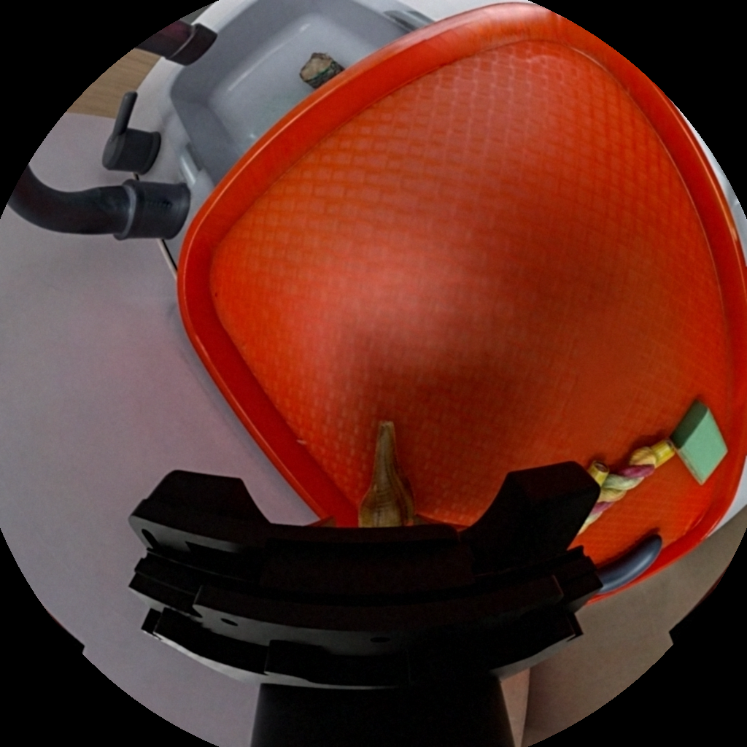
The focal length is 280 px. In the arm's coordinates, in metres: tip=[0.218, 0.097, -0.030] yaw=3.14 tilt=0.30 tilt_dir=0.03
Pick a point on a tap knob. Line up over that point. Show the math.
Tap knob: at (151, 149)
Spot straight below the gripper: (381, 501)
Gap right in the picture ≈ -0.184 m
Gap up in the picture ≈ 0.258 m
Picture right, in the arm's axes = (cos(yaw), sin(yaw)) = (cos(3.14), sin(3.14)) = (-1.000, 0.002)
Picture up, in the arm's axes = (-sin(yaw), cos(yaw)) = (-0.002, -1.000)
Move = gap right × picture right + gap up × picture up = -0.184 × (-1.000, 0.002) + 0.258 × (-0.002, -1.000) = (0.183, -0.258) m
Target = tip + move = (0.218, 0.097) + (0.183, -0.258) = (0.401, -0.161) m
Length of the move = √(0.183² + (-0.258)²) = 0.316 m
Lined up before the move (within 0.02 m)? 0.316 ≥ 0.02, so no
